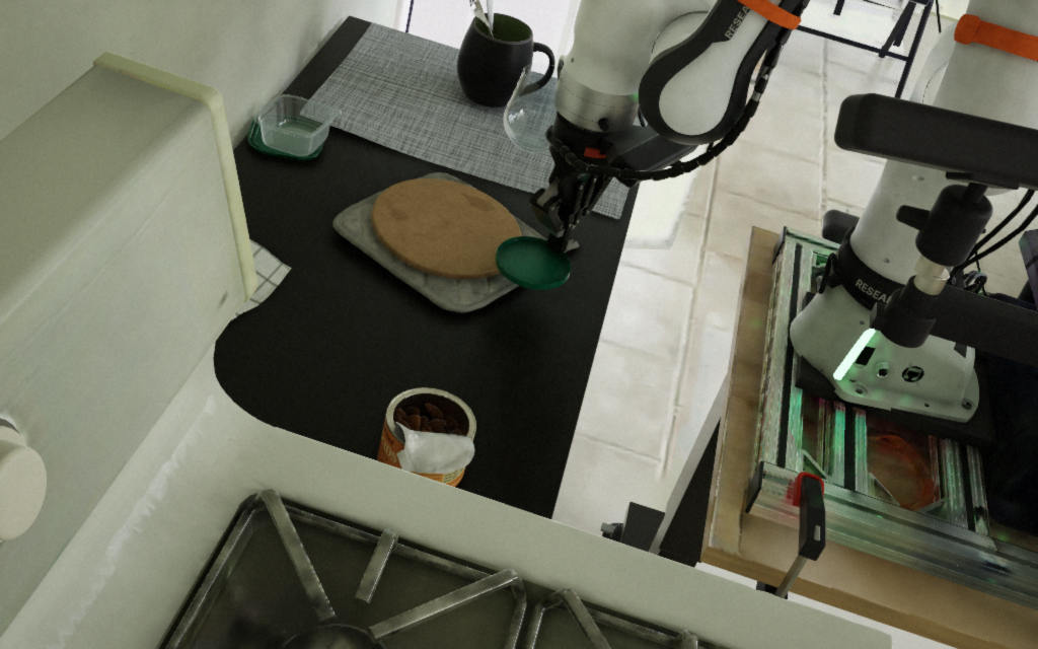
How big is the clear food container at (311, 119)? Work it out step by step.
Physical size ≈ 9.2 cm
Opposite edges: (257, 113), (328, 135)
Size in the image = sqrt((328 - 257)^2 + (135 - 113)^2) = 74 px
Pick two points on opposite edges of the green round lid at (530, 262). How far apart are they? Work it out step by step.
Physical size ≈ 8.7 cm
Opposite edges: (496, 251), (568, 274)
Size in the image = sqrt((568 - 496)^2 + (274 - 251)^2) = 76 px
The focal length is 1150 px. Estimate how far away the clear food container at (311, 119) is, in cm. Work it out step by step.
Depth = focal length * physical size / size in the image = 1150 * 9.2 / 74 = 143.0 cm
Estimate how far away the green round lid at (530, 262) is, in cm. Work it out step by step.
Depth = focal length * physical size / size in the image = 1150 * 8.7 / 76 = 131.6 cm
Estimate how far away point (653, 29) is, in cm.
112.8
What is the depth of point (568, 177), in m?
1.236
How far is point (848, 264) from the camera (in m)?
1.232
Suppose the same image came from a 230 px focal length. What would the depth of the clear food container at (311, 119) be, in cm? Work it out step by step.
Depth = focal length * physical size / size in the image = 230 * 9.2 / 74 = 28.6 cm
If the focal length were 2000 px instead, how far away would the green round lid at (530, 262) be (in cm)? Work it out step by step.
Depth = focal length * physical size / size in the image = 2000 * 8.7 / 76 = 228.9 cm
